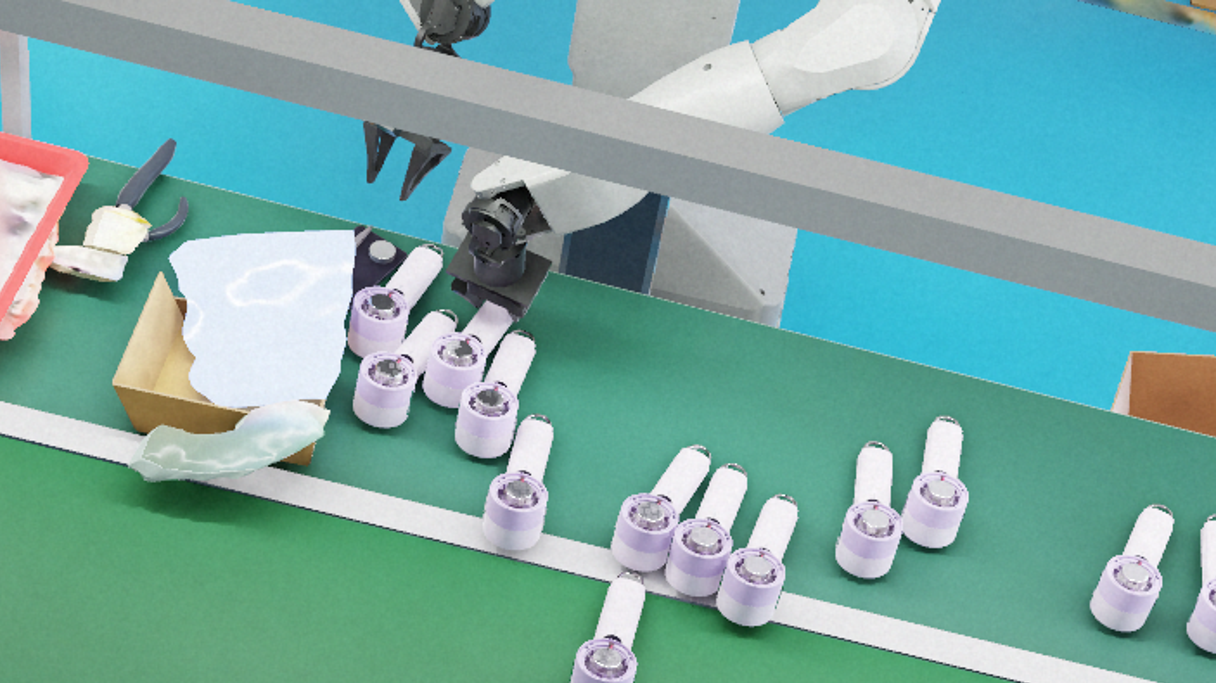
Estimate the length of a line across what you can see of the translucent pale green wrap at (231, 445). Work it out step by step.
Real size ≈ 21.2 cm
Opposite edges: (128, 466), (323, 427)
Size in the image = sqrt((323 - 128)^2 + (466 - 427)^2) = 199 px
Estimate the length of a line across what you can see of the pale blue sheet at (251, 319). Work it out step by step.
Real size ≈ 18.5 cm
Opposite edges: (183, 323), (345, 315)
Size in the image = sqrt((345 - 183)^2 + (323 - 315)^2) = 162 px
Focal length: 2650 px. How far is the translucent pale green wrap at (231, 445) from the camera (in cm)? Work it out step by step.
Depth = focal length * real size / size in the image = 2650 * 21.2 / 199 = 282.3 cm
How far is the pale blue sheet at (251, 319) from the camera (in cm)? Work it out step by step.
Depth = focal length * real size / size in the image = 2650 * 18.5 / 162 = 302.6 cm
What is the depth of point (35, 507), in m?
2.846
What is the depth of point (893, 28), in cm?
274.1
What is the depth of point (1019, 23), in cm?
465.4
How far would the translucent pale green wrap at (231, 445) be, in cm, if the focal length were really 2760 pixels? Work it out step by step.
Depth = focal length * real size / size in the image = 2760 * 21.2 / 199 = 294.0 cm
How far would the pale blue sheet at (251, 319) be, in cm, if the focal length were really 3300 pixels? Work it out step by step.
Depth = focal length * real size / size in the image = 3300 * 18.5 / 162 = 376.9 cm
